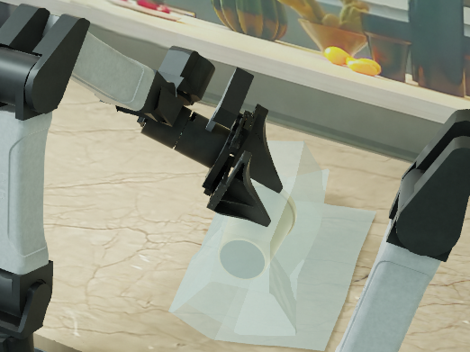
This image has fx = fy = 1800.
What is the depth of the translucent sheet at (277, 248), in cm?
238.4
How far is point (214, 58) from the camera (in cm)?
284.3
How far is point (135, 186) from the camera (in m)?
2.662
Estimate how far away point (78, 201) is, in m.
2.627
